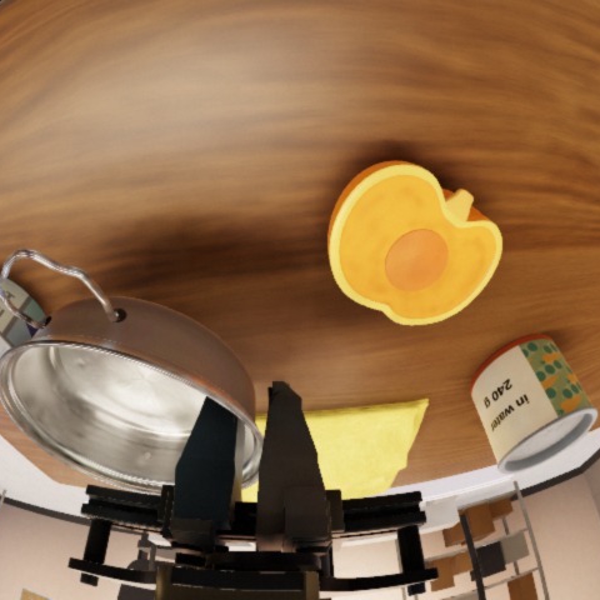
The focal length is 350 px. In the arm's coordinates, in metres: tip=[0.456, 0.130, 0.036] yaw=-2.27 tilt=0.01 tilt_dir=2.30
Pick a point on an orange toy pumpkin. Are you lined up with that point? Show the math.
Orange toy pumpkin: at (411, 248)
Where the gripper would land: (259, 322)
Gap right in the image ≈ 0.046 m
Gap up in the image ≈ 0.054 m
Image right, in the arm's axes = (cos(yaw), sin(yaw)) = (cos(-2.27), sin(-2.27)) = (-0.644, -0.765)
Image up, in the arm's axes = (-sin(yaw), cos(yaw)) = (0.765, -0.644)
Move = gap right × image right + gap up × image up = 0.046 × (-0.644, -0.765) + 0.054 × (0.765, -0.644) = (0.012, -0.070) m
Target = tip + move = (0.456, 0.130) + (0.012, -0.070) = (0.468, 0.060) m
Length of the move = √(0.012² + (-0.070)²) = 0.071 m
Lined up (within 0.02 m)? 0.071 ≥ 0.02, so no
